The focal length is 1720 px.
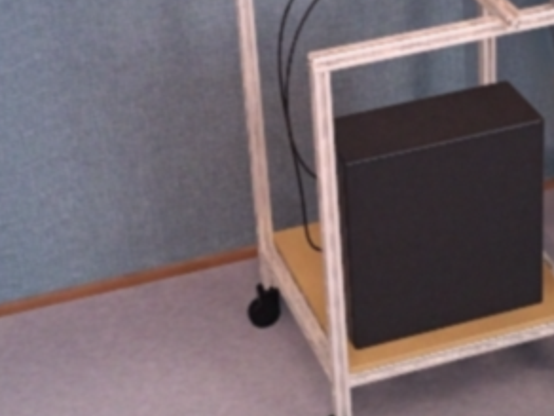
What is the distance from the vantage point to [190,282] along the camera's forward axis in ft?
9.136

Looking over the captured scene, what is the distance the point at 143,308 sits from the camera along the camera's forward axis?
2.734m

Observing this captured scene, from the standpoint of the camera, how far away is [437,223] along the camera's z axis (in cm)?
226.6

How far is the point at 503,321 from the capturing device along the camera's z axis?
2365 mm

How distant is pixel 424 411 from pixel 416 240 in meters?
0.313

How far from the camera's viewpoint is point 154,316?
8.904 feet

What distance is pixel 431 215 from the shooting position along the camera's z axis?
7.405 ft

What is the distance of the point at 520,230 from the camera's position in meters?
2.315

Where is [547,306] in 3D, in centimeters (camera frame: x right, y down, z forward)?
(37.6, 13.7, 238.7)

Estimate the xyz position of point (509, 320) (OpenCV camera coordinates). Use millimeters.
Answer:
(320, 154, 2367)

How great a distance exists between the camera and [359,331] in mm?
2316

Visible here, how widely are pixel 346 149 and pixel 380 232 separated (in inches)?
4.91

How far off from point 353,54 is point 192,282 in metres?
0.814

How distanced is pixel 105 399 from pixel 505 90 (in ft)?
2.462

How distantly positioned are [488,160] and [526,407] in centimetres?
40.9

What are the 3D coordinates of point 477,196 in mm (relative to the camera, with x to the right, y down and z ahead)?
(264, -15, 2264)

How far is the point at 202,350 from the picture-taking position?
262.8 centimetres
